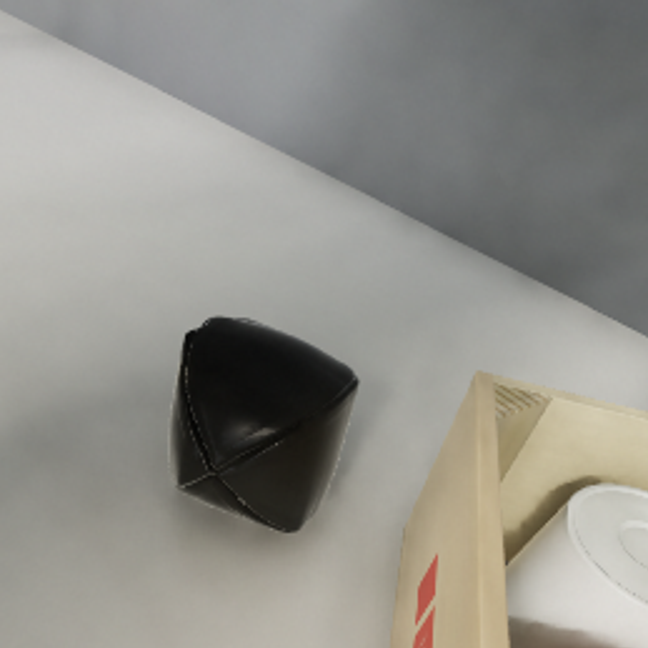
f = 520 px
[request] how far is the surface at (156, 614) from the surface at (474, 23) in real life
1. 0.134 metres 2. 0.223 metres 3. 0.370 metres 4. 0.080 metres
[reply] 3. 0.370 metres
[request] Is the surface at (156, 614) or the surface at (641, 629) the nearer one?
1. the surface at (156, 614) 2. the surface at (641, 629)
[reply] 2. the surface at (641, 629)
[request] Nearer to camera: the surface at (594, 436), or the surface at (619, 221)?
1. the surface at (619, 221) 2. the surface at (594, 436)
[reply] 2. the surface at (594, 436)
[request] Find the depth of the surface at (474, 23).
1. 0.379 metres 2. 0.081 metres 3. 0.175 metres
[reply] 1. 0.379 metres
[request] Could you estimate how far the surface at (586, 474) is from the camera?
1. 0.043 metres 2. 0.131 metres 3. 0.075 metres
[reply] 2. 0.131 metres
